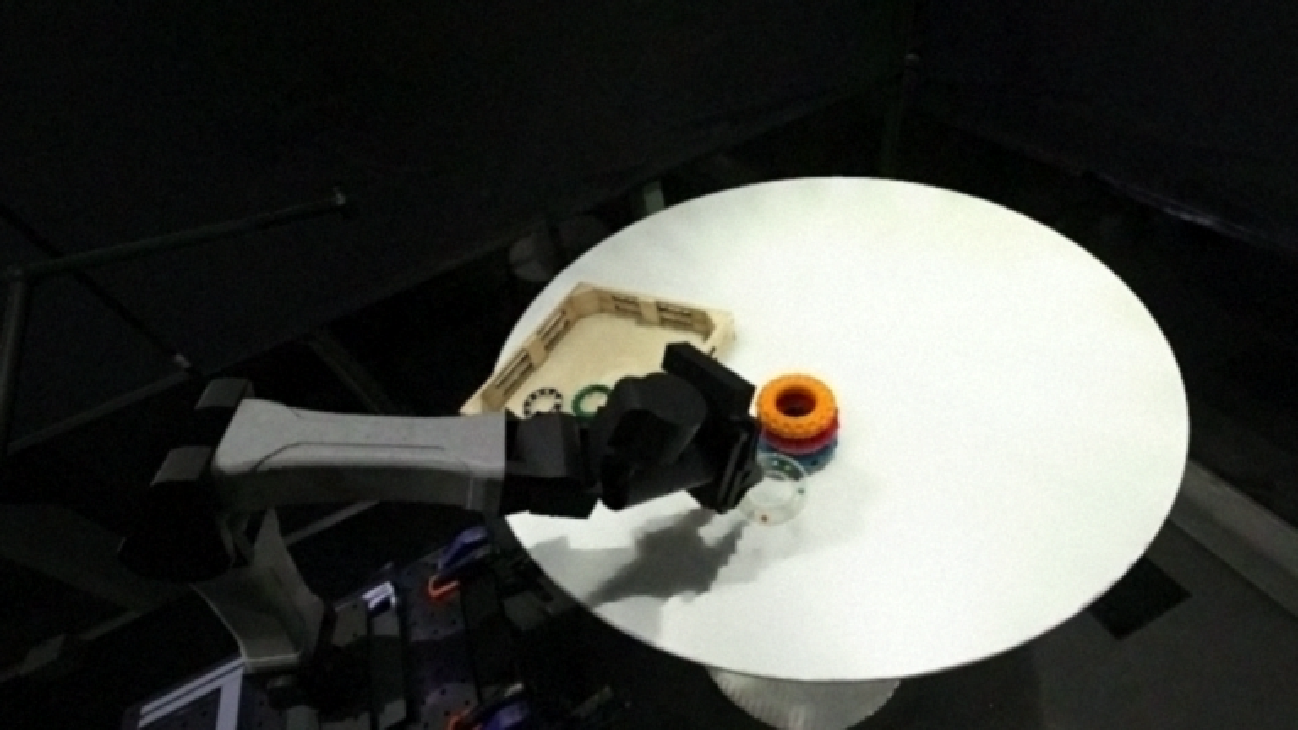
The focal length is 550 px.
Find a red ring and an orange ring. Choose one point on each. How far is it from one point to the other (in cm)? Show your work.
Red ring: at (810, 445), depth ≈ 61.6 cm
Orange ring: at (828, 406), depth ≈ 61.0 cm
Difference across the image ≈ 4.8 cm
Depth difference = 61.6 - 61.0 = 0.6 cm
Total distance = √(difference across the image² + depth difference²) = √(4.8² + 0.6²) = 4.8 cm
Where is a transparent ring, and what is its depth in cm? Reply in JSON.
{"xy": [779, 462], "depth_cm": 58.5}
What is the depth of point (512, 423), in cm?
43.7
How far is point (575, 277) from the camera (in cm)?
103.6
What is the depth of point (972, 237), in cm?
87.2
